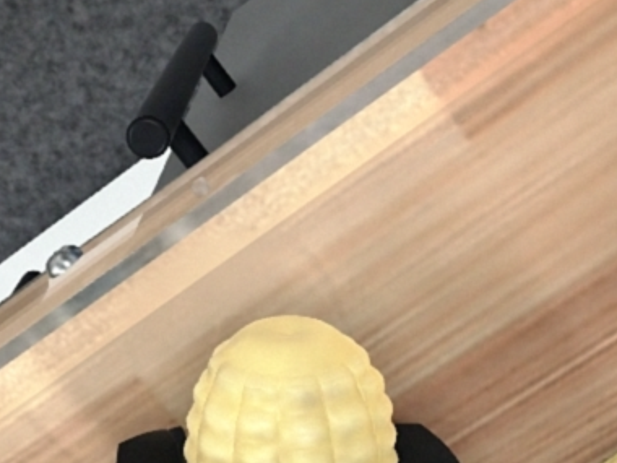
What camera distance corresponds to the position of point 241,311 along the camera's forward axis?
0.21 metres

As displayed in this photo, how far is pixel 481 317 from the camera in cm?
21.0

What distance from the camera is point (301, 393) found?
0.17 metres

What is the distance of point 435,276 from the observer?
0.680ft

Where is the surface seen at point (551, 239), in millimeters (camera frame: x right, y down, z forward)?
(41, 1, 205)

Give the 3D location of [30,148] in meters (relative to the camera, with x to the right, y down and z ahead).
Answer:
(-0.185, -0.055, 0.819)

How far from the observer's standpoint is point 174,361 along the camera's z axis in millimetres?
212

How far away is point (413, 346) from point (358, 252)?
0.02 metres

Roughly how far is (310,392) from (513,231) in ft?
0.17

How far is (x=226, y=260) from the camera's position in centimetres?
20.7

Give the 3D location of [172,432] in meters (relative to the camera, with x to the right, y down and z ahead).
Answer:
(-0.022, 0.032, 0.196)

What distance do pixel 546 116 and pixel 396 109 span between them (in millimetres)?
24

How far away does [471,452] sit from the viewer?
0.22m

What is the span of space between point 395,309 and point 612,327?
3.8 cm

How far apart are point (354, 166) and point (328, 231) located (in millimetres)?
12

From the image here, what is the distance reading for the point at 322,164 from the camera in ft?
0.66

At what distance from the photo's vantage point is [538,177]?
7.95 inches
